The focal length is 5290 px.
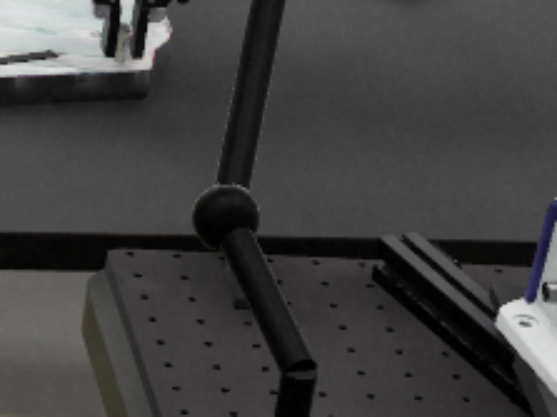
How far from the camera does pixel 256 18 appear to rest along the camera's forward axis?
10.218 feet

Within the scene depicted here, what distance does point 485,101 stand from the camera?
3633mm

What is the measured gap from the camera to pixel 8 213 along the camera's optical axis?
3.358 metres

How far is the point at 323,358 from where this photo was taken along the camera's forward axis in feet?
10.612

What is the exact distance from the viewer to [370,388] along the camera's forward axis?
320.7 cm

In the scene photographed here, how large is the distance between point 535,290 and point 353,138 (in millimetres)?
346

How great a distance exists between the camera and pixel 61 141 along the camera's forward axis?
136.56 inches

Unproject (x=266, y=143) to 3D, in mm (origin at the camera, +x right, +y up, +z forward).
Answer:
(-8, 43, 3514)

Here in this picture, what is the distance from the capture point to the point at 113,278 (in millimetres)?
3301

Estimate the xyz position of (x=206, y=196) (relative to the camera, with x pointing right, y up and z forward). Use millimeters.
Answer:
(-42, 7, 3036)

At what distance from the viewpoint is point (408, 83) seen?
3640 millimetres

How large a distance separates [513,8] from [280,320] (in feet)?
2.760

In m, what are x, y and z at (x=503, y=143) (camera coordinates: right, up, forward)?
(0.152, 0.044, 3.572)

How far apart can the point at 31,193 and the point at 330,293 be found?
21.4cm

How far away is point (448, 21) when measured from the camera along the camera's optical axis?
375.1cm
